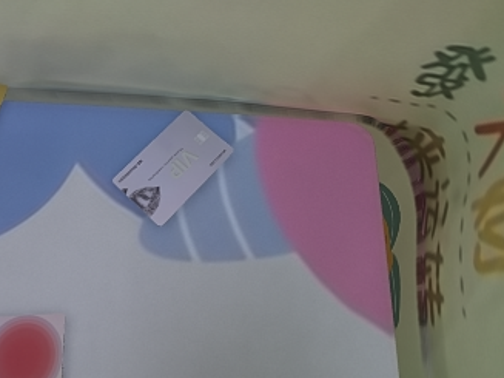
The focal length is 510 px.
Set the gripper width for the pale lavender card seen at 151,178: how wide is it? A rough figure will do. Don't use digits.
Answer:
Two inches
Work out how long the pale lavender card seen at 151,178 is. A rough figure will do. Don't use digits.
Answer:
Three inches
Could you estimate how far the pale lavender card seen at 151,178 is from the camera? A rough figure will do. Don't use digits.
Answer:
Sixteen inches
